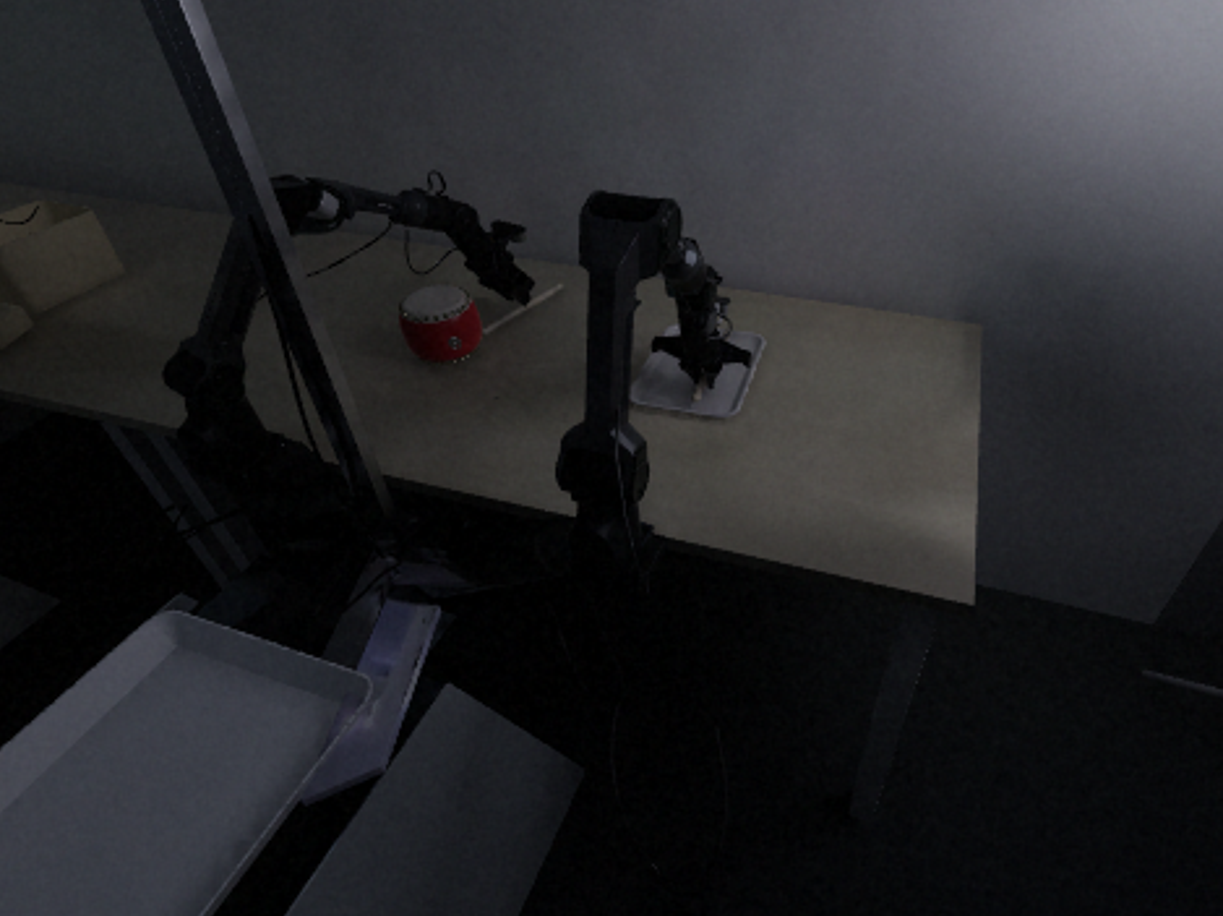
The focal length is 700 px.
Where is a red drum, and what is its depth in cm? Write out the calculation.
Location: (439, 309)
Opposite edges: (428, 287), (453, 362)
Size in pixels = √((453 - 428)² + (362 - 287)²) = 79 px
Physical size ≈ 14.3 cm
Depth = focal length × physical size / size in pixels = 700 × 14.3 / 79 = 126.7 cm
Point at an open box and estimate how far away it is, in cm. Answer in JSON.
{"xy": [66, 244], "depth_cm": 144.6}
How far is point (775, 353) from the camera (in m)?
1.30
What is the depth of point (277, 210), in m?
0.64
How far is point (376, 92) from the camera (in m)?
1.46
